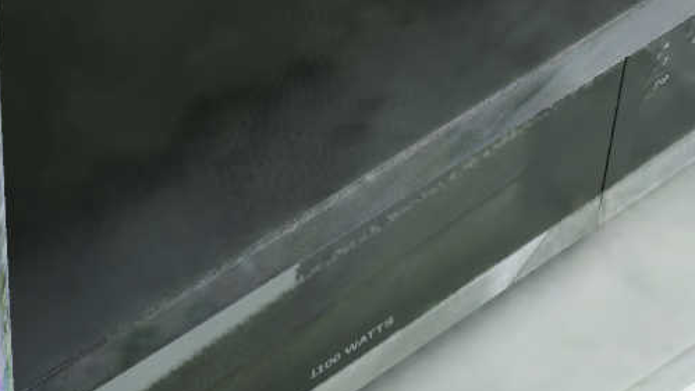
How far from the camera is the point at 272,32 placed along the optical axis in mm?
1773

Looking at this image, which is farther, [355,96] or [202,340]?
[202,340]

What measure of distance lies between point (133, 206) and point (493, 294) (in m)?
0.581

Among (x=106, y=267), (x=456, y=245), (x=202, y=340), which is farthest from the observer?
(x=456, y=245)

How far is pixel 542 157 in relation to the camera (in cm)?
217.7

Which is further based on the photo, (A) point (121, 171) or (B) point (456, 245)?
(B) point (456, 245)

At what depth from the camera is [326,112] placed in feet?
5.739

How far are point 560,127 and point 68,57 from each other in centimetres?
47.5

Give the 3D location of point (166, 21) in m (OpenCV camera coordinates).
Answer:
(-0.083, -0.080, 1.774)

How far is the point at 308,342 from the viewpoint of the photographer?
2.137 metres

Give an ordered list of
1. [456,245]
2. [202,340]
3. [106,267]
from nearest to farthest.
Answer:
[106,267] → [202,340] → [456,245]

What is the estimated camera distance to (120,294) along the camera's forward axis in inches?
66.47

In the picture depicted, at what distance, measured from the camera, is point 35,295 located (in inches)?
66.38

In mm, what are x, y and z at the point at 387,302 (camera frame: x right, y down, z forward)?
(23, 60, 2172)

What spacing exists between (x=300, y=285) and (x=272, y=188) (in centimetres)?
35.8

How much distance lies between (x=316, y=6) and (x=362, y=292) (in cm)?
38.4

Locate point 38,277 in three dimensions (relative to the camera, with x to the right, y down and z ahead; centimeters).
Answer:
(-13.5, 3.6, 169.1)

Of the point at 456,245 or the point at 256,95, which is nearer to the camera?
the point at 256,95

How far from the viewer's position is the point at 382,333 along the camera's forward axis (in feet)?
7.206

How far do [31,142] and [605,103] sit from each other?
53.6cm

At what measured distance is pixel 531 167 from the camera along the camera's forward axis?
217.6cm

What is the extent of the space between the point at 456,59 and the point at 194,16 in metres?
0.122

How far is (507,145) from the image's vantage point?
6.999 feet
